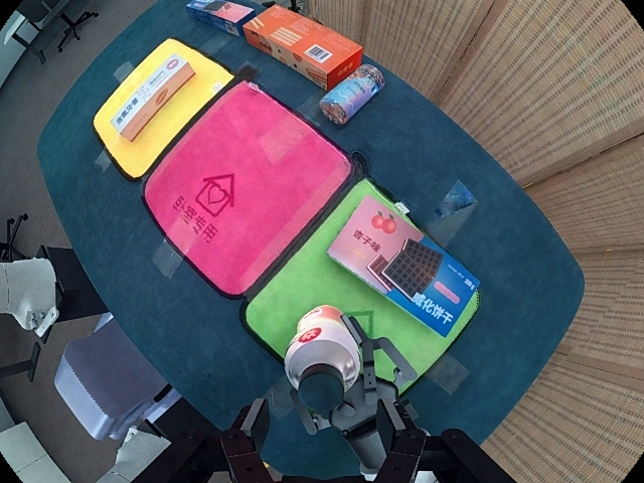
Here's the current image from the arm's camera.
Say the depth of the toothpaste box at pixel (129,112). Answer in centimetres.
37.3 centimeters
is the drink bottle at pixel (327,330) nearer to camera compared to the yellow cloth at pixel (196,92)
yes
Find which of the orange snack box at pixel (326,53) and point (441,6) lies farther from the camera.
point (441,6)
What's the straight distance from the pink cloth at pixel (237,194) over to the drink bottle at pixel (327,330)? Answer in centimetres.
27.6 centimeters
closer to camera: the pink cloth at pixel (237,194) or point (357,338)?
point (357,338)
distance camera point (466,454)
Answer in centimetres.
7.1 centimeters
